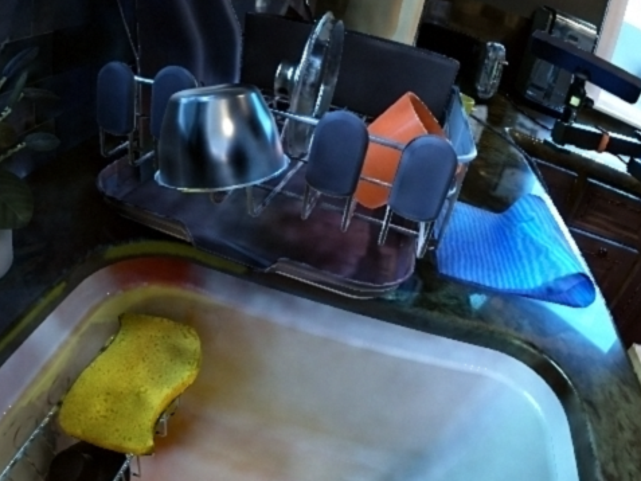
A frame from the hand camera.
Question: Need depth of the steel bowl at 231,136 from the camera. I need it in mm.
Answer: 237

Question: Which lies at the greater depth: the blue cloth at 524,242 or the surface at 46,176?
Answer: blue cloth at 524,242

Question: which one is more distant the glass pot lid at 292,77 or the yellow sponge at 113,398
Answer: glass pot lid

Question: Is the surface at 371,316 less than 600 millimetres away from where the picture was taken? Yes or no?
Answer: Yes.

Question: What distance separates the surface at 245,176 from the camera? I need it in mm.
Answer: 246

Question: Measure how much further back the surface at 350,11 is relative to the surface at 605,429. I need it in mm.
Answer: 434

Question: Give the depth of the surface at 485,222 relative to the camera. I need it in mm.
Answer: 491

